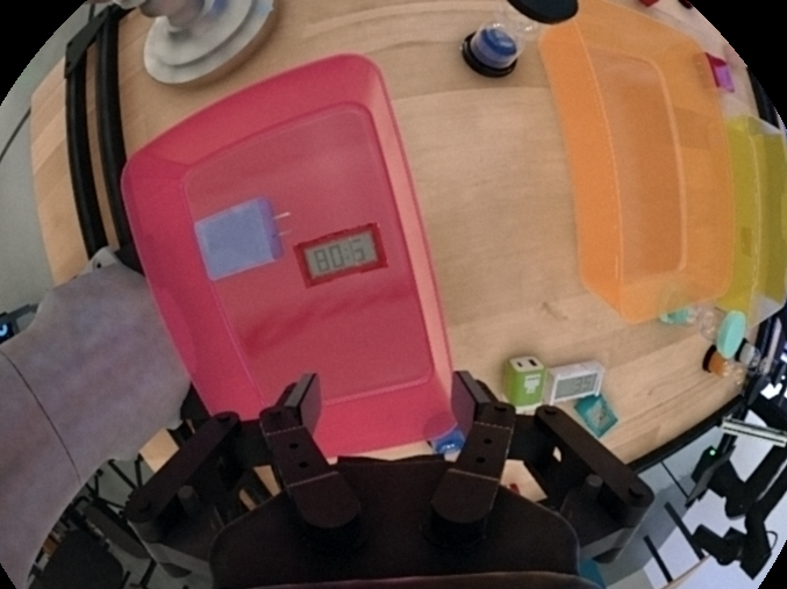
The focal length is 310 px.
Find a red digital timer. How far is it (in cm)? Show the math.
Pixel: (369, 255)
Edges: (298, 266), (383, 243)
Span in the image = sqrt((383 - 298)**2 + (266 - 243)**2) = 88 px
Actual span ~ 6.3 cm
Distance = focal length * actual span / span in the image = 310 * 6.3 / 88 = 22.2 cm
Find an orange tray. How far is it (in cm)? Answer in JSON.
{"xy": [644, 138], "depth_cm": 18.1}
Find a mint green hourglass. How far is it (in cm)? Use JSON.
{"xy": [718, 329], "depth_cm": 16.6}
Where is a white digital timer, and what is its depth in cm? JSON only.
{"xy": [562, 383], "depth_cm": 26.4}
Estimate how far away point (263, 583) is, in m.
0.041
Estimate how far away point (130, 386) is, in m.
0.158
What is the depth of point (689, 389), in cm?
30.1
